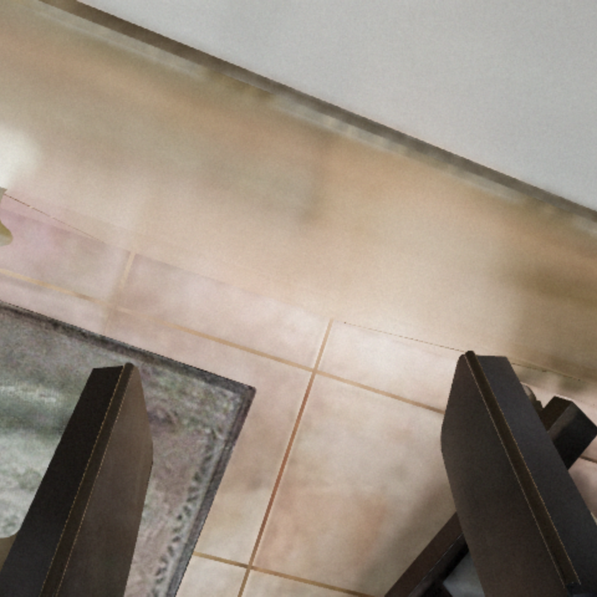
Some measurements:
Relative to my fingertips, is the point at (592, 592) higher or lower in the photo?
lower
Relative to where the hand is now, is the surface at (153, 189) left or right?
left
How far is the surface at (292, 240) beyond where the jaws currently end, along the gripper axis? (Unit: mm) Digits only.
39
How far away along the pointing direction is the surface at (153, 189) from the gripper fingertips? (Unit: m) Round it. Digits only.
0.04
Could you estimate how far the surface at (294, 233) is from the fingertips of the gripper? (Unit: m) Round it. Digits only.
0.03
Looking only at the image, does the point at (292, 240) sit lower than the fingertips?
no
